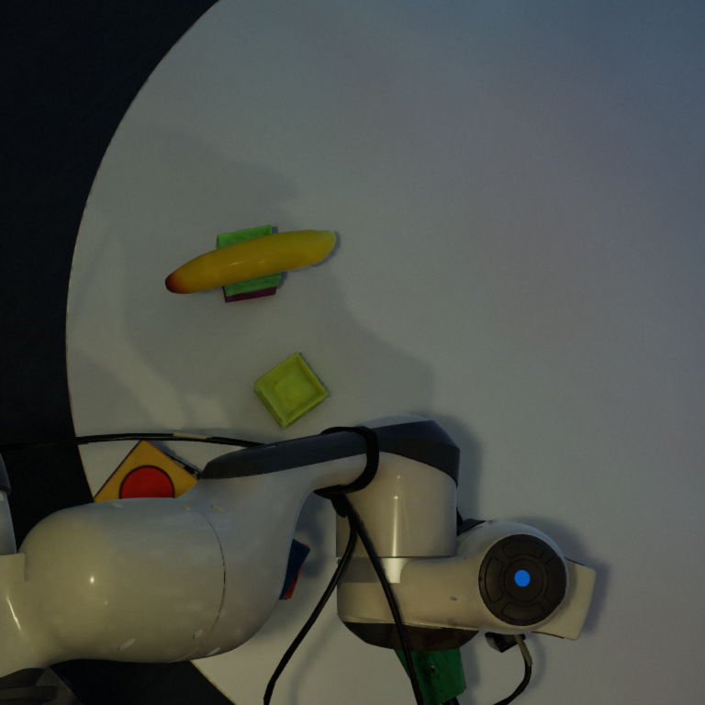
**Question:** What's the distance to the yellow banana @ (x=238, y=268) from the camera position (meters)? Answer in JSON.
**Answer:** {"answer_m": 1.54}

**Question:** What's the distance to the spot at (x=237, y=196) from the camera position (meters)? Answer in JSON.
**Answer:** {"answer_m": 1.69}

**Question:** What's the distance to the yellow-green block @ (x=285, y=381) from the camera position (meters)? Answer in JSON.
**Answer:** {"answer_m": 1.62}

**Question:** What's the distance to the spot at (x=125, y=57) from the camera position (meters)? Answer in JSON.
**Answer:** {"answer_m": 2.46}

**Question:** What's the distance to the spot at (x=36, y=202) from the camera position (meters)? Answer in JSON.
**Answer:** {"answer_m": 2.42}

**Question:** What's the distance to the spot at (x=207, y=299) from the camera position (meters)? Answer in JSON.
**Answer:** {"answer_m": 1.67}

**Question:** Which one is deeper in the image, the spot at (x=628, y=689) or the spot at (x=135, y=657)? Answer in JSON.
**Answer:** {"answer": "spot at (x=628, y=689)"}

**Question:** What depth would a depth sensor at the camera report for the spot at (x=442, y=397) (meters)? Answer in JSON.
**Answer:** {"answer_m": 1.68}

